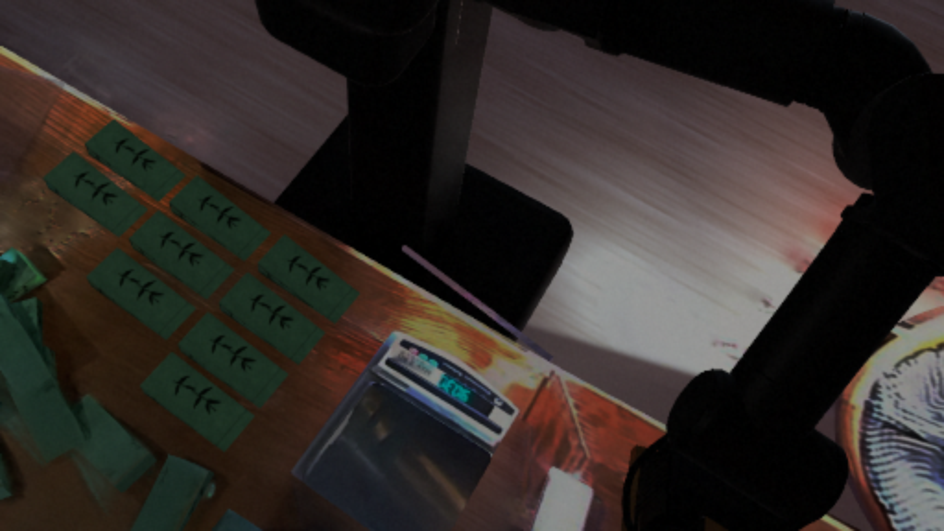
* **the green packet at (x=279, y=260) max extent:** 13.3 cm
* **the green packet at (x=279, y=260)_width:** 5.8 cm
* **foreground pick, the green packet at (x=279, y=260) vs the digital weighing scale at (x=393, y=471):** the digital weighing scale
